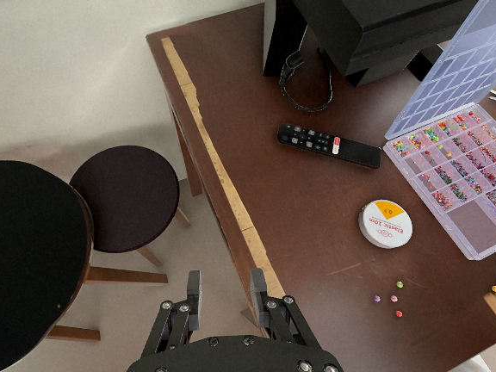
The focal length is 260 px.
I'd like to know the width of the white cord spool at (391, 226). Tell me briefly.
Looks like 2.7 inches.

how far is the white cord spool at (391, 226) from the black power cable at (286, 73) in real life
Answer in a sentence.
My estimate is 10.8 inches.

